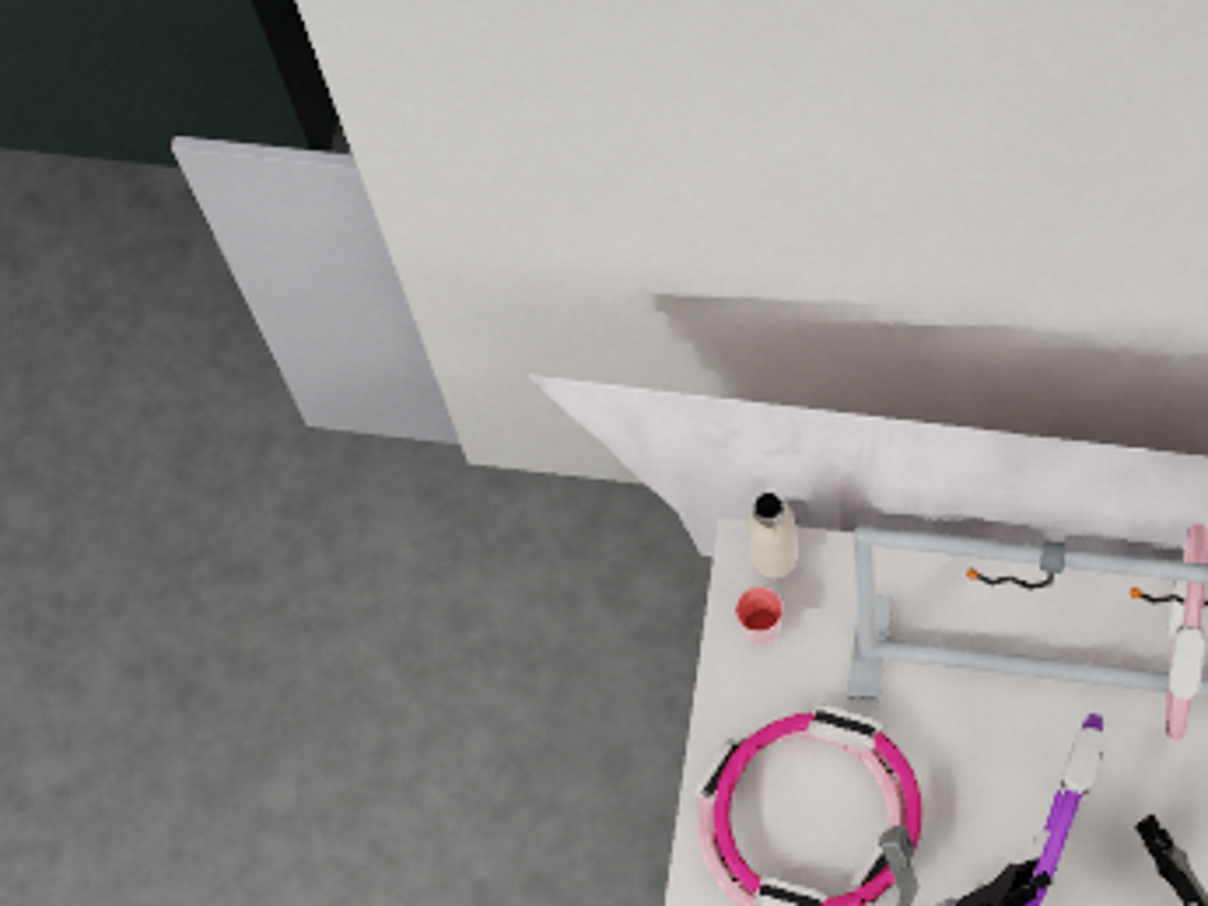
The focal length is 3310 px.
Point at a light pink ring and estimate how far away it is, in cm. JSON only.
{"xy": [730, 746], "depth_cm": 449.8}
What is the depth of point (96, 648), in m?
5.422
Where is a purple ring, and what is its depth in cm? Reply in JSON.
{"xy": [1066, 799], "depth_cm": 409.6}
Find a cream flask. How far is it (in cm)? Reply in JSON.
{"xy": [772, 540], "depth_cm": 445.3}
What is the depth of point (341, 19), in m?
3.989
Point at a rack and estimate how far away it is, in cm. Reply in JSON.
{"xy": [870, 669], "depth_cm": 454.4}
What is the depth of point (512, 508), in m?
5.448
